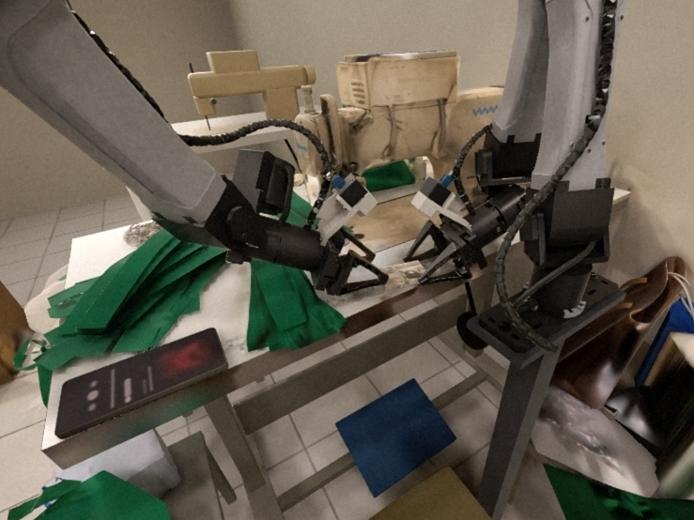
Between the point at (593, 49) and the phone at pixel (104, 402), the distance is 594 millimeters.
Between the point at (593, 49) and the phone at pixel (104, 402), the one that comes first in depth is the point at (593, 49).
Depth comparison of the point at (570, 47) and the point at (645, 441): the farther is the point at (645, 441).
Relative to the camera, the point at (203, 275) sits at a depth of 590 millimeters.
